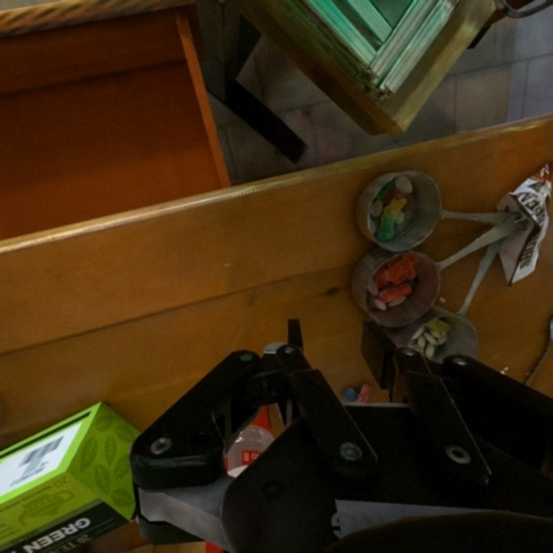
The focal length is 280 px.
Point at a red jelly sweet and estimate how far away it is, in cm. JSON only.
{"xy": [390, 295], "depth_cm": 26.6}
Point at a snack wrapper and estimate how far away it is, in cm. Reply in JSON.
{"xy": [526, 243], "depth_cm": 23.5}
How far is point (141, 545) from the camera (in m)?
0.348
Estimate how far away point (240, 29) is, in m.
0.775
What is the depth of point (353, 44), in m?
0.253
